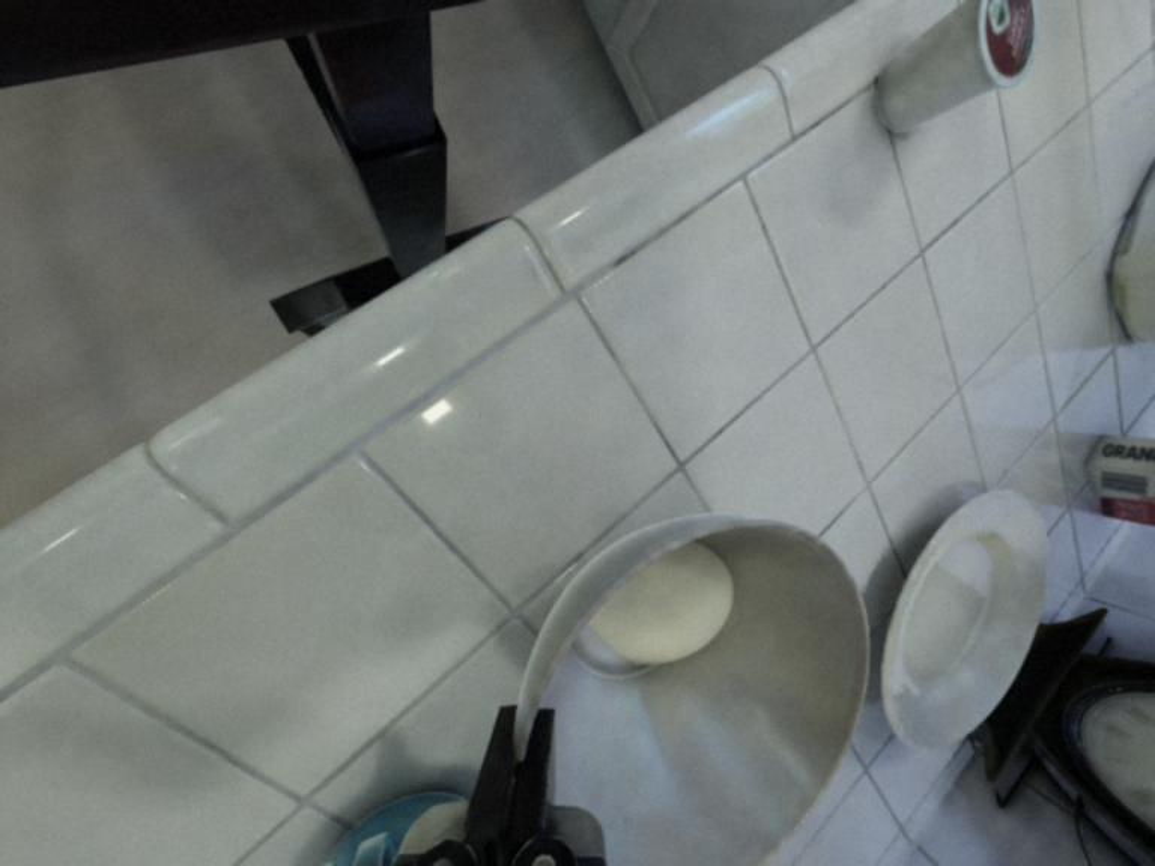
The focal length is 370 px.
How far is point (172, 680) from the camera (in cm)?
13.2
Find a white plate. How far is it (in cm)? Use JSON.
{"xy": [937, 702], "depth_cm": 29.4}
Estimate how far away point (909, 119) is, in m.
0.205
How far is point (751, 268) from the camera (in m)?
0.196
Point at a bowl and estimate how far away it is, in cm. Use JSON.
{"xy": [679, 755], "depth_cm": 14.7}
